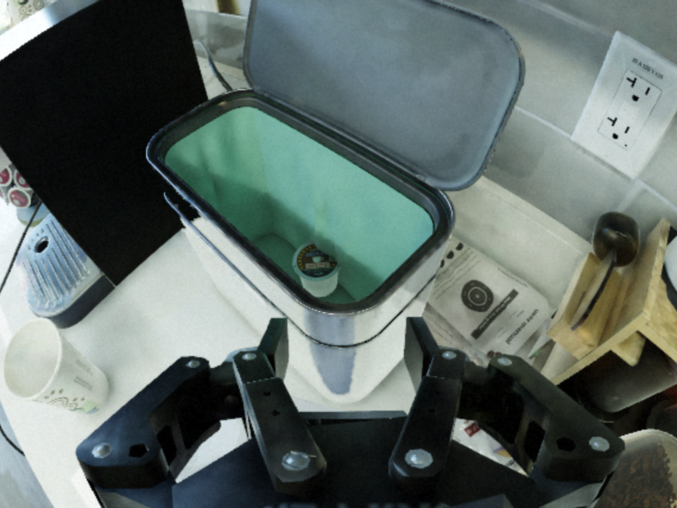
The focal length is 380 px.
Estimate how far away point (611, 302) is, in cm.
27.1
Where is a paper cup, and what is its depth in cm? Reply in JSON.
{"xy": [27, 353], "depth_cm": 30.9}
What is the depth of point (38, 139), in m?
0.258
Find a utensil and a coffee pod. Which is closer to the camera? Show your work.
Utensil: at (607, 268), depth ≈ 24.2 cm
Coffee pod: at (316, 278), depth ≈ 36.9 cm
Compare the depths: 24.2 < 36.9
Answer: utensil
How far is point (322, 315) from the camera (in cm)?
19.2
